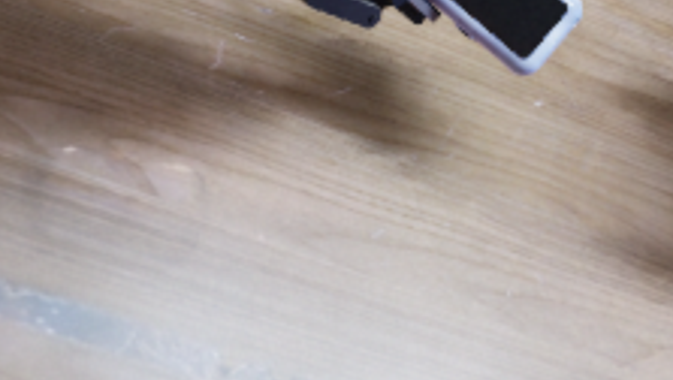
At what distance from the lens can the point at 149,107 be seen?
2.385ft

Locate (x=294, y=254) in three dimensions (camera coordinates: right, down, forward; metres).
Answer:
(-0.022, 0.035, 0.718)

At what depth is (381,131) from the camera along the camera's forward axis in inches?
30.07

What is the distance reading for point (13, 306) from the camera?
2.178ft

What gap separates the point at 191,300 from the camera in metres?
0.691

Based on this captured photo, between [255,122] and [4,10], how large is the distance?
144 millimetres

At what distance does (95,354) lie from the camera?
666 mm

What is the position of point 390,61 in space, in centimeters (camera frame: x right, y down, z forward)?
(3.3, -7.7, 78.4)

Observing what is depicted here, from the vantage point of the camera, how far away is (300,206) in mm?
730

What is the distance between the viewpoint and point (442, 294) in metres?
0.734

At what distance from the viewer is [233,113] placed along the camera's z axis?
0.740 m

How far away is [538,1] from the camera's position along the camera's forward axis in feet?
2.195

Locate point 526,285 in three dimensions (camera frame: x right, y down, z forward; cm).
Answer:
(11.0, 5.5, 75.2)
